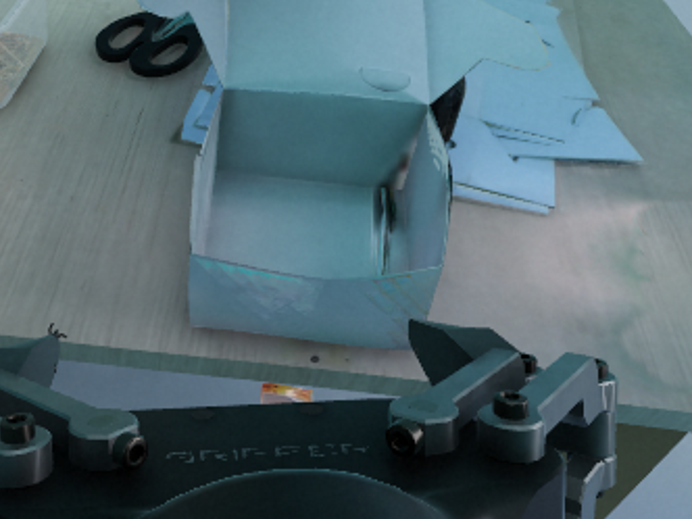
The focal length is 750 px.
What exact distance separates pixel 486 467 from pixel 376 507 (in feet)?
0.126

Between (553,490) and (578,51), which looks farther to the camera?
(578,51)

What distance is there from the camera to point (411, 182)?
1.547 ft

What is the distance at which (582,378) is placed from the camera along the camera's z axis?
148mm

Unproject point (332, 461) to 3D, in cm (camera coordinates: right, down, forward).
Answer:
(-0.3, 3.1, 12.2)

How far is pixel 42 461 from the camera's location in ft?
0.360

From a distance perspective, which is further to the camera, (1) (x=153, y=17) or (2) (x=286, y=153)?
(1) (x=153, y=17)

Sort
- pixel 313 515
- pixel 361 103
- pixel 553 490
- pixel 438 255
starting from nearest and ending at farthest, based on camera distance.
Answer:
pixel 313 515
pixel 553 490
pixel 438 255
pixel 361 103

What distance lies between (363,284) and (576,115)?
289 mm

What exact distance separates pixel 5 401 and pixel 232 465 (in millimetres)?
45

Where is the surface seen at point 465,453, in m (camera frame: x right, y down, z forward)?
(0.018, 0.030, 0.126)

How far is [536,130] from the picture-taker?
55.3 centimetres

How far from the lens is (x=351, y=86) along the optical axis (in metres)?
0.441

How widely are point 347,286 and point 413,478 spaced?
24.3 centimetres

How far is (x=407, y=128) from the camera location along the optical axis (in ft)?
1.509

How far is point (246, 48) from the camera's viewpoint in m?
0.441

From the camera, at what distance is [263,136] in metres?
0.460
